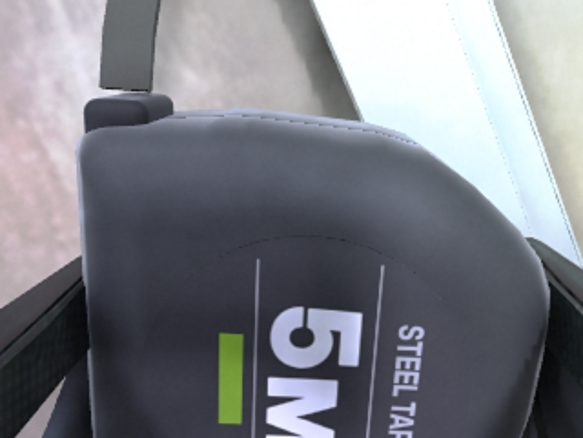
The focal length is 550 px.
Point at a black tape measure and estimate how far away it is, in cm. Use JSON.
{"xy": [266, 280], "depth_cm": 6.7}
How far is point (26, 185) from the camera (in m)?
0.169
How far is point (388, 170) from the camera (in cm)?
6.6
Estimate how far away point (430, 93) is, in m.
0.145
